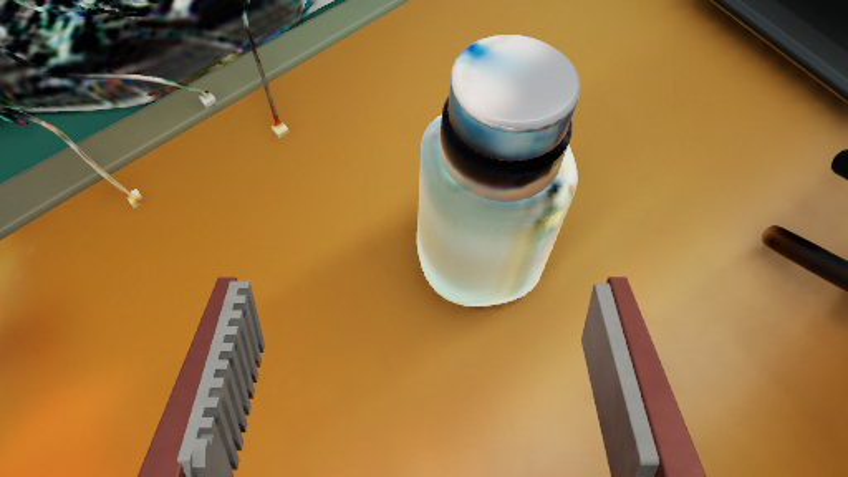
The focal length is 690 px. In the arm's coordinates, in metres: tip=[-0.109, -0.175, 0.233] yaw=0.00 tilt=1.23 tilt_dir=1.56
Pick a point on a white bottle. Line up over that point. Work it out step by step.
White bottle: at (496, 201)
Going straight down, the gripper lands at: (408, 462)
Error right in the image ≈ 0.029 m
Error up in the image ≈ 0.076 m
Image right, in the arm's axes = (cos(yaw), sin(yaw)) = (cos(0.00), sin(0.00)) = (1.000, 0.000)
Image up, in the arm's axes = (-sin(yaw), cos(yaw)) = (0.000, 1.000)
Move = error right · image right + error up · image up = 0.029 · (1.000, 0.000) + 0.076 · (0.000, 1.000) = (0.029, 0.076) m
New position = tip + move = (-0.109, -0.175) + (0.029, 0.076) = (-0.080, -0.099) m
Length of the move = √(0.029² + 0.076²) = 0.081 m
Lined up already (within 0.02 m)? 0.081 ≥ 0.02, so no
